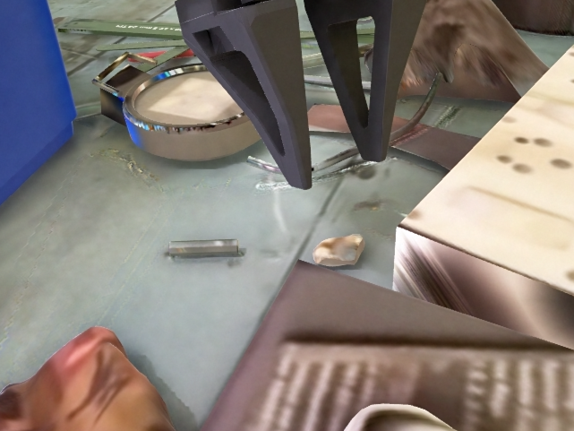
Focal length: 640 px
- spatial distance the spot at pixel x=5, y=190 to the long green strip at pixel x=168, y=44: 20 cm
- spatial distance the short metallic cylinder at pixel x=173, y=248 to the spot at pixel x=464, y=236: 14 cm
- spatial distance the round dark-rimmed disc at pixel x=183, y=107 to the spot at pixel x=38, y=400: 20 cm
- spatial distance the spot at pixel x=331, y=357 to the spot at pixel x=561, y=74: 22 cm
